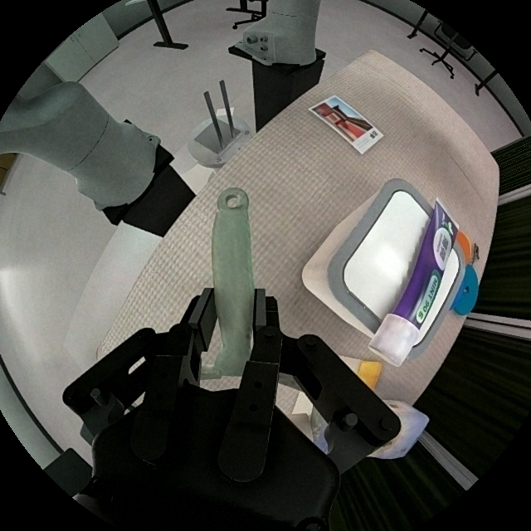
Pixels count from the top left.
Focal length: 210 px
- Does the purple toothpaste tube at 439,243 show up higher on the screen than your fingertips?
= yes
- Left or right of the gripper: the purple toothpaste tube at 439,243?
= right
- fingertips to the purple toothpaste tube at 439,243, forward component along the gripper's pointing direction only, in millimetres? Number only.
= 30
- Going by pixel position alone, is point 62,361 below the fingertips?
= yes
